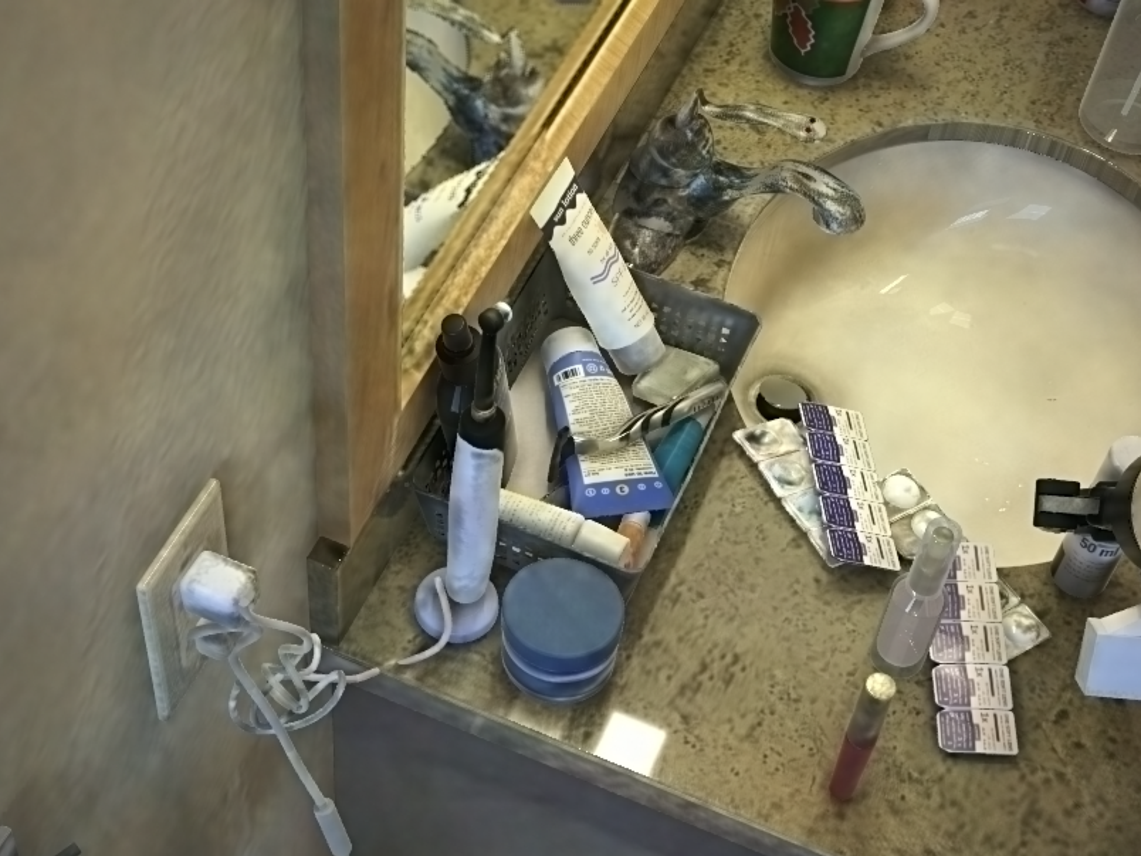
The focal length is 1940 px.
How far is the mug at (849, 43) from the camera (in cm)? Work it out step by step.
Physical size ≈ 10.3 cm
Edge pixels: (769, 43), (905, 43)
Size in pixels = 905 − 769 = 136 px
Depth = focal length × physical size / size in pixels = 1940 × 10.3 / 136 = 146.9 cm
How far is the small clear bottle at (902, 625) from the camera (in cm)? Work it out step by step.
Physical size ≈ 3.3 cm
Edge pixels: (880, 617), (933, 638)
Size in pixels = √((933 − 880)² + (638 − 617)²) = 57 px
Depth = focal length × physical size / size in pixels = 1940 × 3.3 / 57 = 112.3 cm
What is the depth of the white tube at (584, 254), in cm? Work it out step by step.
Physical size ≈ 14.3 cm
Edge pixels: (547, 184), (647, 370)
Size in pixels = √((647 − 547)² + (370 − 184)²) = 211 px
Depth = focal length × physical size / size in pixels = 1940 × 14.3 / 211 = 131.5 cm
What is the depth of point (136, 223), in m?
0.739
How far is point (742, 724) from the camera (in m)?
1.144
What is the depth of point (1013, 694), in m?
1.169
